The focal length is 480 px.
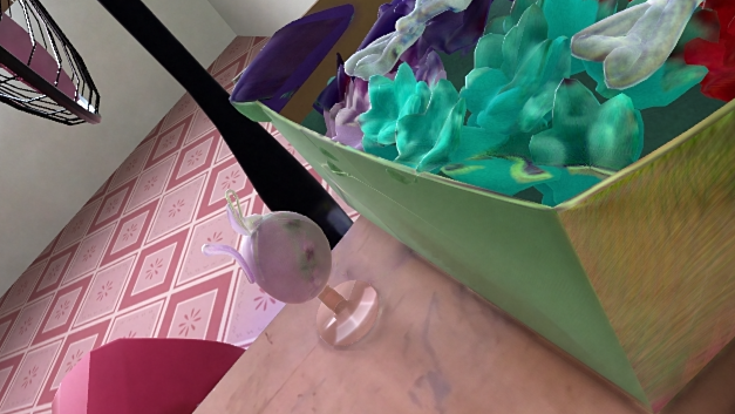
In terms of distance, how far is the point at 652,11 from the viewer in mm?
175

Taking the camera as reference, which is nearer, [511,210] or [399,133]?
[511,210]

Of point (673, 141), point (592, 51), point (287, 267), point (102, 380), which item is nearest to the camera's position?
point (673, 141)

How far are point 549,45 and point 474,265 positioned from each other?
0.10 metres

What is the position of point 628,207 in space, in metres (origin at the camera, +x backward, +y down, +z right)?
(-0.142, 0.000, 0.067)

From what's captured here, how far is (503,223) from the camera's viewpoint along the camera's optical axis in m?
0.16

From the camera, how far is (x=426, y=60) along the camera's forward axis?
25.9 cm

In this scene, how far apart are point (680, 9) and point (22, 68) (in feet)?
1.11

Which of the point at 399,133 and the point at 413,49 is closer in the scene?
the point at 399,133

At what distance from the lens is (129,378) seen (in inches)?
25.51

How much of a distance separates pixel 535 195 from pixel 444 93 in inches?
2.17

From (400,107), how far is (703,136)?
0.328ft

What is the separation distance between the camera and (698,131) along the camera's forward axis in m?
0.14

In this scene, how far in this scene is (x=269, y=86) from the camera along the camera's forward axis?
0.29 m

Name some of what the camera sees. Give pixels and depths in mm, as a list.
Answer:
- teal flower [422, 153]: 181 mm
- round stand [353, 318]: 325 mm

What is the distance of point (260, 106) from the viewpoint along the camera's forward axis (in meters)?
0.28

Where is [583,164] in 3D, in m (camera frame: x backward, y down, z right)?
(-0.165, -0.013, 0.065)

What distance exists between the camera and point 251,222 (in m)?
0.27
